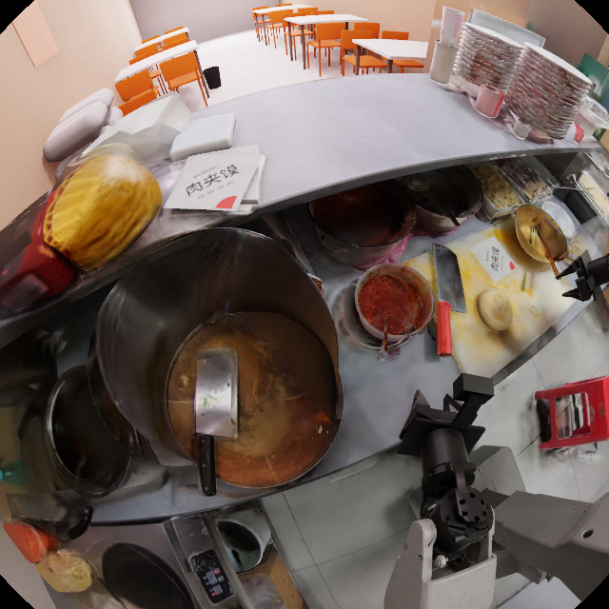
The spot at x=335, y=180 lies at a distance from the white paper bag at x=498, y=254 of about 600 millimetres.
Between the red handled cleaver at x=443, y=263 and the spot at x=197, y=312, the nearer to the camera turns out to be the spot at x=197, y=312.
The scene depth at the white paper bag at x=498, y=254 is 675 millimetres.
The spot at x=91, y=164 lies at roughly 332 millimetres from the camera.
Looking at the spot at x=335, y=180 and the spot at x=148, y=352, the camera sits closer to the spot at x=335, y=180.
The range from the camera to the spot at x=188, y=346 is 547 millimetres.
Along the camera's viewing axis, the spot at x=125, y=236 is 334 millimetres out.
